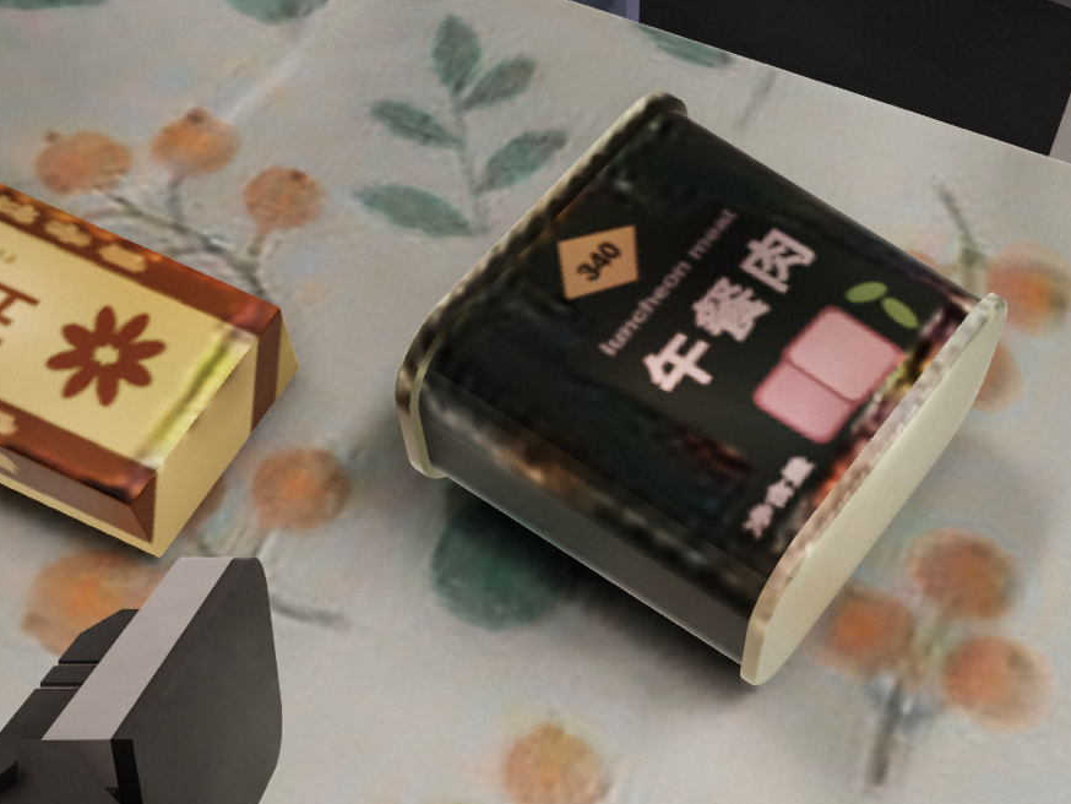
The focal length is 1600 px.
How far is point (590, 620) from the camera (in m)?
0.347
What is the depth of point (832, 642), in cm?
34.7
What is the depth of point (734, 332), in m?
0.318
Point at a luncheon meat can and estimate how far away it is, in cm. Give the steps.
Position in the image: (741, 417)
Opposite edges: (494, 245), (901, 507)
Size in pixels = sqrt((901 - 494)^2 + (507 - 245)^2) = 484 px
Actual size: about 10.0 cm
Distance = focal length * actual size / size in pixels = 1600 * 10.0 / 484 = 33.1 cm
